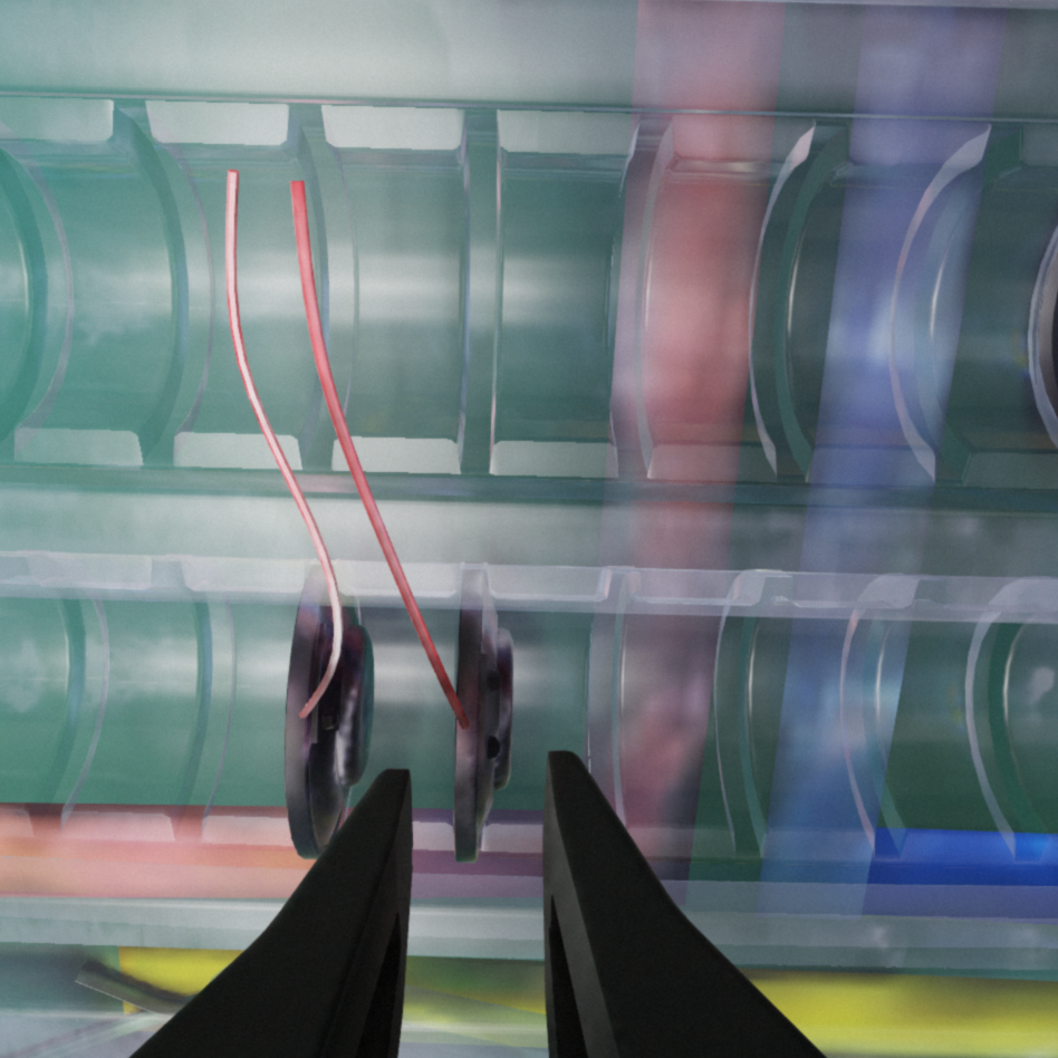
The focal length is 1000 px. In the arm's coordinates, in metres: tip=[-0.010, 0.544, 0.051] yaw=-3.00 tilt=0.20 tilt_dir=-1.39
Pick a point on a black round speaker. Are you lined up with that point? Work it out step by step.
Black round speaker: pixel (482, 717)
Spot straight below the gripper: (479, 766)
Offset right in the picture ~ 0.000 m
Offset up in the picture ~ 0.005 m
Picture right, in the arm's axes = (cos(yaw), sin(yaw)) = (cos(-3.00), sin(-3.00)) = (-0.990, -0.141)
Picture up, in the arm's axes = (-sin(yaw), cos(yaw)) = (0.141, -0.990)
Move = offset right * picture right + offset up * picture up = 0.000 * (-0.990, -0.141) + 0.005 * (0.141, -0.990) = (0.001, -0.005) m
Target = tip + move = (-0.010, 0.544) + (0.001, -0.005) = (-0.009, 0.539) m
Length of the move = sqrt(0.001**2 + (-0.005)**2) = 0.005 m
Lined up (within 0.02 m)? 0.005 < 0.02, so yes
